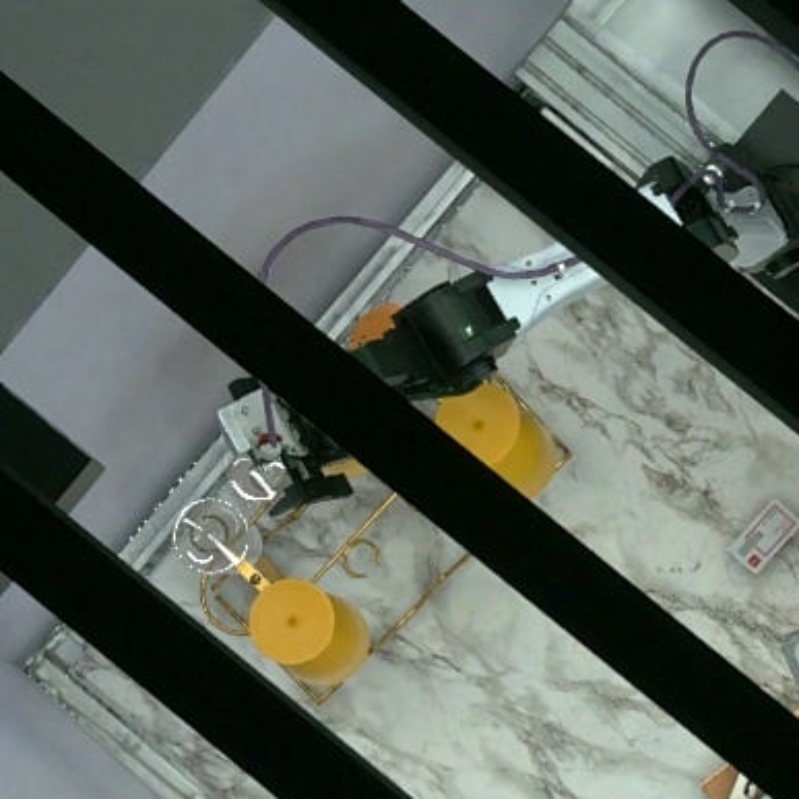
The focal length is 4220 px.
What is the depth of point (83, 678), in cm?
403.3
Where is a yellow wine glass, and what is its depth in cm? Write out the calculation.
Location: (285, 618)
Endpoints: (289, 670), (328, 592)
Size in pixels = √((328 - 289)² + (670 - 592)²) = 87 px
Physical size ≈ 7.8 cm
Depth = focal length · physical size / size in pixels = 4220 · 7.8 / 87 = 378.3 cm
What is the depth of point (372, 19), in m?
1.955
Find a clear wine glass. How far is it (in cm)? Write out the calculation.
Location: (211, 533)
Endpoints: (216, 498), (216, 576)
Size in pixels = 576 - 498 = 78 px
Physical size ≈ 6.8 cm
Depth = focal length · physical size / size in pixels = 4220 · 6.8 / 78 = 367.9 cm
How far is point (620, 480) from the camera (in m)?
4.047
